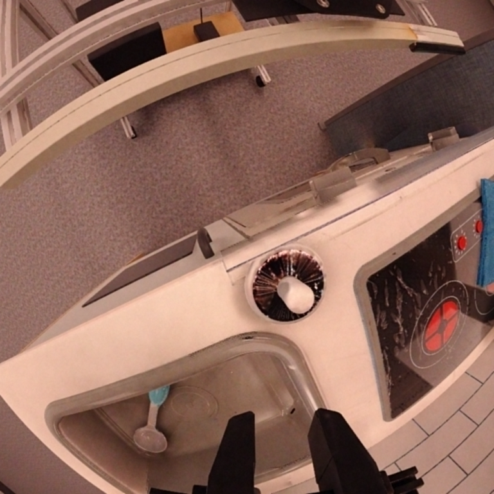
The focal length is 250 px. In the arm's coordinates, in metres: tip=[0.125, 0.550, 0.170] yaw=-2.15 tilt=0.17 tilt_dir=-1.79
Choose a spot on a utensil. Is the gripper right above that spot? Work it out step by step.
Utensil: at (145, 435)
Spot straight below the gripper: (246, 328)
Gap right in the picture ≈ -0.115 m
Gap up in the picture ≈ -0.154 m
Picture right, in the arm's axes = (cos(yaw), sin(yaw)) = (cos(-2.15), sin(-2.15)) = (-0.547, -0.837)
Picture up, in the arm's axes = (-sin(yaw), cos(yaw)) = (0.837, -0.547)
Move = gap right × picture right + gap up × picture up = -0.115 × (-0.547, -0.837) + (-0.154) × (0.837, -0.547) = (-0.066, 0.180) m
New position = tip + move = (0.125, 0.550) + (-0.066, 0.180) = (0.059, 0.730) m
Distance to move = √((-0.066)² + 0.180²) = 0.192 m
Lined up (within 0.02 m)? 0.192 ≥ 0.02, so no
